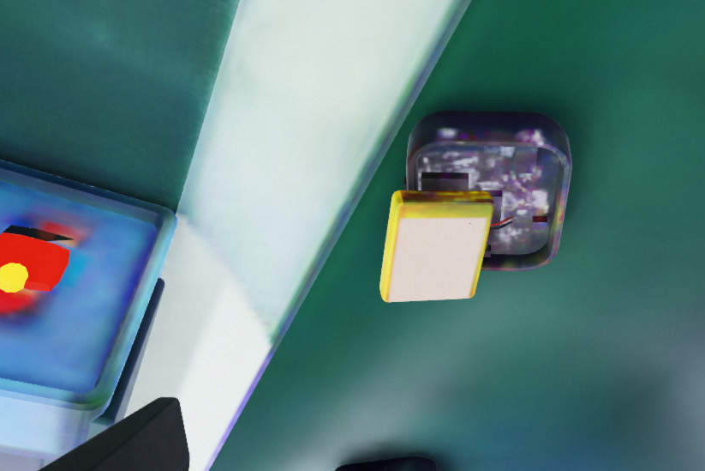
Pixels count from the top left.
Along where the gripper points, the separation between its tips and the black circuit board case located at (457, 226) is eight centimetres.
